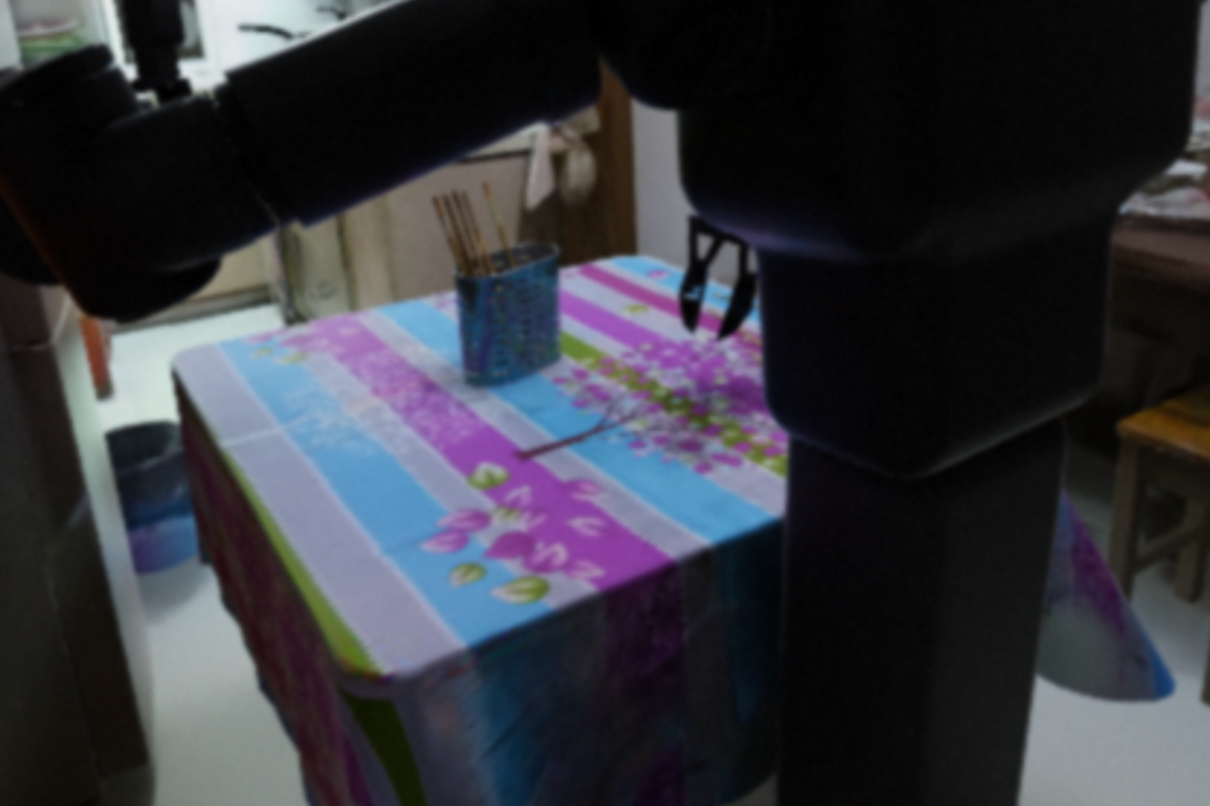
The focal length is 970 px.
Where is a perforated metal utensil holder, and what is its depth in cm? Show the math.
Pixel: (522, 298)
Endpoints: (505, 250), (511, 383)
Size in the image = sqrt((511 - 505)^2 + (383 - 250)^2) = 133 px
True size ≈ 17.2 cm
Depth = focal length * true size / size in the image = 970 * 17.2 / 133 = 125.4 cm
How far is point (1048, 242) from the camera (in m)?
0.622
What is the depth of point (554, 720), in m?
0.776
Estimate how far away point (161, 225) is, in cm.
44.4
